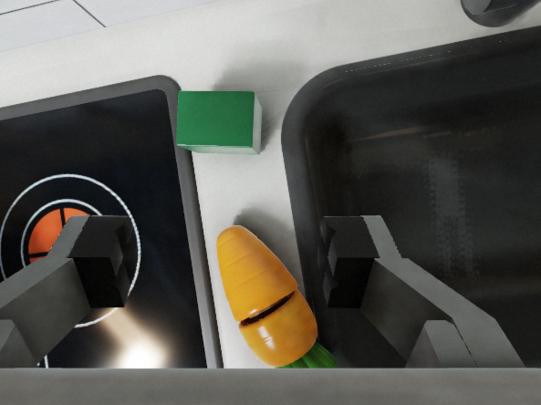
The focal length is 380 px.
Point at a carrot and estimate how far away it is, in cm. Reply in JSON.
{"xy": [250, 290], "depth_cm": 18.0}
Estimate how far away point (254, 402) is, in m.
0.050
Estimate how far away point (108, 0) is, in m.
0.199
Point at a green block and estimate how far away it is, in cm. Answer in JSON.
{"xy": [221, 122], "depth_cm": 17.8}
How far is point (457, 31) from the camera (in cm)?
19.9
